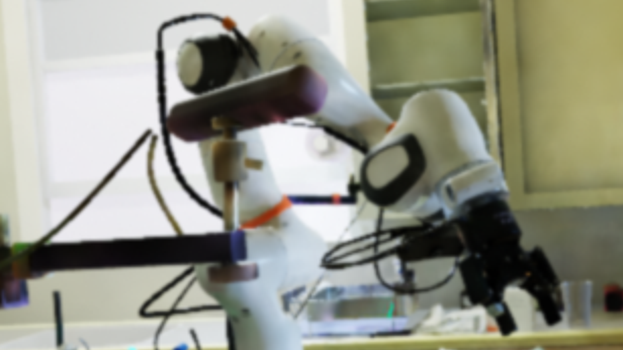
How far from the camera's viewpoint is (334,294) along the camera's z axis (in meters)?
2.54

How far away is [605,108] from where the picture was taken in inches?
84.92

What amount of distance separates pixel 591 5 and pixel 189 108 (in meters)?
1.87

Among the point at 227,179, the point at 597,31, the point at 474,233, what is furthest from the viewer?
the point at 597,31

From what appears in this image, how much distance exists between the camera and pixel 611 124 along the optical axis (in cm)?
215.2

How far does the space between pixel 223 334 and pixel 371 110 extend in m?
1.43

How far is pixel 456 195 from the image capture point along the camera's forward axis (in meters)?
0.90

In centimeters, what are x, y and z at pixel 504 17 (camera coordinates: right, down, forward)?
(57.7, -47.0, 223.2)

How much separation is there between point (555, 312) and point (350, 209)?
1730mm

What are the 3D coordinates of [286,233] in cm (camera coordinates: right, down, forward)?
(-4.0, 9.9, 126.7)

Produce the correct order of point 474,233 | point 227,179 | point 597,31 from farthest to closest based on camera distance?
point 597,31 > point 474,233 > point 227,179

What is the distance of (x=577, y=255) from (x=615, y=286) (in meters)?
0.22

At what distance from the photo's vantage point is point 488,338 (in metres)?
1.97

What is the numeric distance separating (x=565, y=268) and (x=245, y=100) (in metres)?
2.15

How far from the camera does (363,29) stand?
2.35 meters

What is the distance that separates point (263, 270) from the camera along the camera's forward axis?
3.948ft

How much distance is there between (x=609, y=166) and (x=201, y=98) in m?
1.83

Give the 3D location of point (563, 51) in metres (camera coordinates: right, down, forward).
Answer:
(0.745, -0.365, 2.191)

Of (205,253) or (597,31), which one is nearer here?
(205,253)

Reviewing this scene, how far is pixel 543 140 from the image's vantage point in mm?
2202

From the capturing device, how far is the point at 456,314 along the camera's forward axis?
7.434 ft

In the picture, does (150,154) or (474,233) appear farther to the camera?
(474,233)

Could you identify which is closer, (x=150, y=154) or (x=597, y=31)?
(x=150, y=154)
